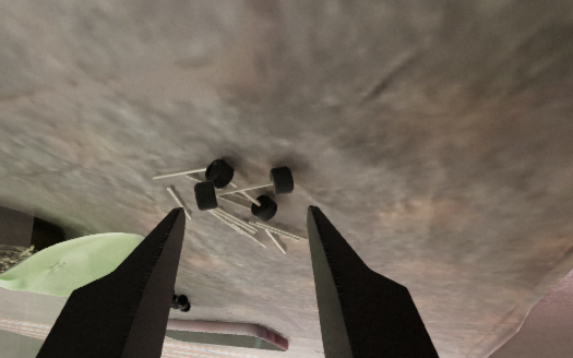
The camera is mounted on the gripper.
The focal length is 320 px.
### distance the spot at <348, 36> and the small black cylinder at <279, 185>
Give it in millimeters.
45 mm

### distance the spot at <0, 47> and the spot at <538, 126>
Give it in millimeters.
133 mm

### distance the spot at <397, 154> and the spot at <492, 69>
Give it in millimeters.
30 mm

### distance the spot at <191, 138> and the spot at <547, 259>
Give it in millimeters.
142 mm

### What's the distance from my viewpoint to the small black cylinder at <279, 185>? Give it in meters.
0.097 m

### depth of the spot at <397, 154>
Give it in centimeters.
9.4 cm

